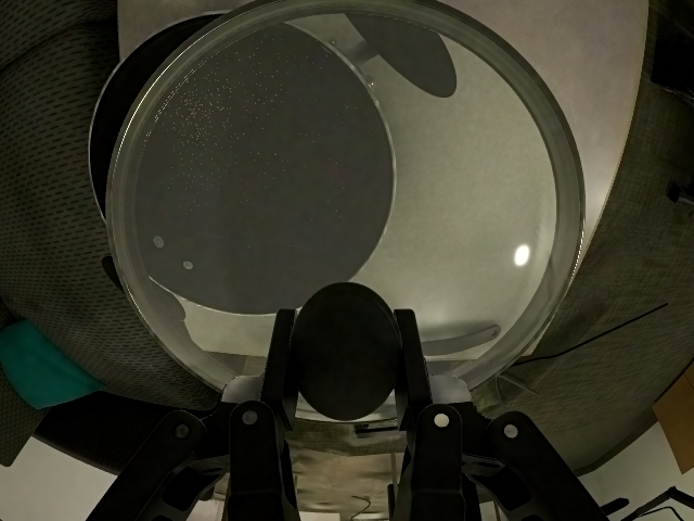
depth reading for the teal cushion located at column 25, row 350 = 44.1 cm
pixel column 130, row 415 distance to camera = 62.2 cm
straight-line distance pixel column 117, row 155 to pixel column 130, row 415 = 81.0 cm
extra camera distance pixel column 106, row 97 compared to pixel column 286, row 344 = 6.0 cm
pixel column 117, row 155 depth estimate = 10.6 cm
measured distance pixel column 106, row 97 to the teal cushion located at column 25, row 350 = 69.4 cm
pixel column 206, row 405 depth value = 63.3 cm
pixel column 52, row 335 z distance from camera = 47.1 cm
